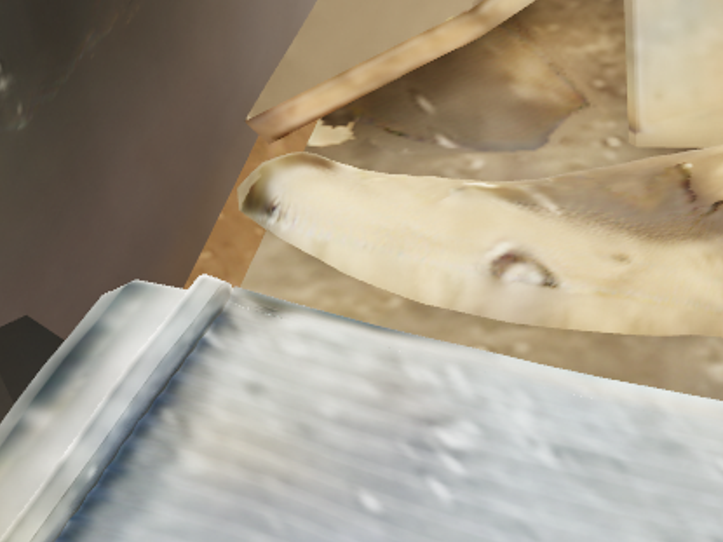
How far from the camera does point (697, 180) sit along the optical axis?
1.709 ft

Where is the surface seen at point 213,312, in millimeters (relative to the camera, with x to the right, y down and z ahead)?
(-52, 15, 448)

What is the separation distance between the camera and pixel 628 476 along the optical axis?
14.65 inches

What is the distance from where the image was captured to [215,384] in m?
0.428

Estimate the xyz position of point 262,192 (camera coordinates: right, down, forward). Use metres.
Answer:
(-0.045, -0.037, 0.581)

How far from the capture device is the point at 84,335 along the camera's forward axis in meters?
0.453

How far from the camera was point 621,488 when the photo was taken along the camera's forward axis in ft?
1.210

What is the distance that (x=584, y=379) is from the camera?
400 mm

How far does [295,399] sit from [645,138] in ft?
0.832

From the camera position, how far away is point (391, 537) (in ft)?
1.220

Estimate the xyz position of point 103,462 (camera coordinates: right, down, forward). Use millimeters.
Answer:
(-81, 61, 408)

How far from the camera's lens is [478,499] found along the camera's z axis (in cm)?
37.6

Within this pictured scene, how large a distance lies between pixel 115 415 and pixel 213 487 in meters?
0.042

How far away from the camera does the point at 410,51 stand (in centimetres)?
57.4
